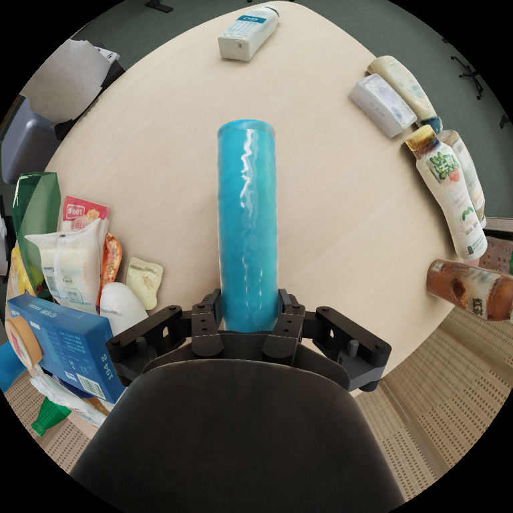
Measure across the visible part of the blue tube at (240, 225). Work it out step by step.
Actual span ≈ 4.2 cm
Edge pixels: (217, 226), (277, 225)
Apparent span = √((277 - 217)² + (226 - 225)²) = 60 px
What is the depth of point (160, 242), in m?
0.221
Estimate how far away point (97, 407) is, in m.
0.251
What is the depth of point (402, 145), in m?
0.199
